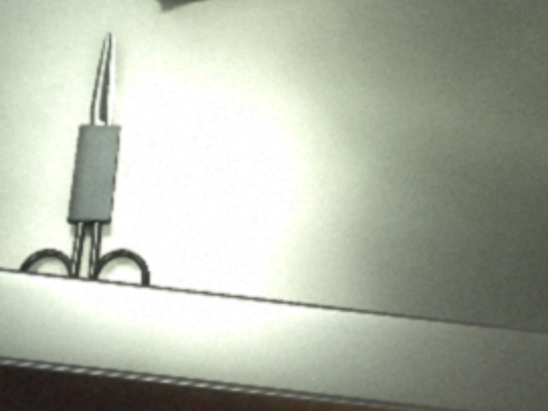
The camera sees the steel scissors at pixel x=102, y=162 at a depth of 45.2 centimetres.
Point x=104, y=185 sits 44.6 centimetres from the camera.
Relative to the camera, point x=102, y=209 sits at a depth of 44.0 centimetres.
